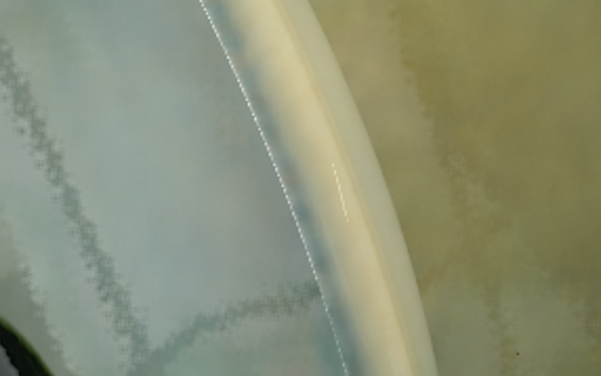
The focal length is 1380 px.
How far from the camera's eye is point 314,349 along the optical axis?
128mm

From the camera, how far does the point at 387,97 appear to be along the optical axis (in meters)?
0.19

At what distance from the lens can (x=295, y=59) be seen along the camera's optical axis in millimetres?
89

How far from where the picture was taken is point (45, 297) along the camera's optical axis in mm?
180

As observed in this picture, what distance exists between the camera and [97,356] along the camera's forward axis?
172mm

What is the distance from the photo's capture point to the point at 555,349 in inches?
7.17

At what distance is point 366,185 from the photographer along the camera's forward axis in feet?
0.31

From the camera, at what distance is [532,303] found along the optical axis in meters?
0.18

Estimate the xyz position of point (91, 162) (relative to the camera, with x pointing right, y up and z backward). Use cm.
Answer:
(-2.3, 0.3, -15.3)

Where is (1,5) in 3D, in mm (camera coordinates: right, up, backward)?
(-34, 21, -158)

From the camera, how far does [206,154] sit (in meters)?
0.13

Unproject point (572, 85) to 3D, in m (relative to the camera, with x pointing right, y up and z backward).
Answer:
(0.032, 0.012, -0.163)

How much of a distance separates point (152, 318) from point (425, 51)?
55 mm

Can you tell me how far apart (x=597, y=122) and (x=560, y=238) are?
19 millimetres
